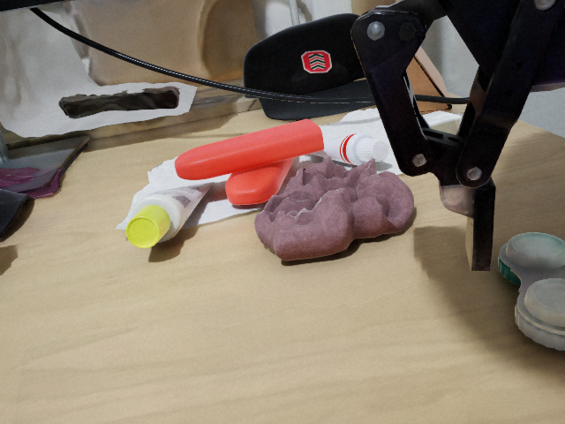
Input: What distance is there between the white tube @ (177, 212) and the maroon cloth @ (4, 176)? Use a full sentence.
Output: The white tube @ (177, 212) and the maroon cloth @ (4, 176) are 12 in apart.
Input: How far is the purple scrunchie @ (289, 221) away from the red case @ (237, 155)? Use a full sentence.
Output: In the real scene, the purple scrunchie @ (289, 221) and the red case @ (237, 155) are separated by 4 in, point to point.
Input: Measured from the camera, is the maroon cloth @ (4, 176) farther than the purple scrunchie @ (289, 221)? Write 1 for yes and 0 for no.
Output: 1
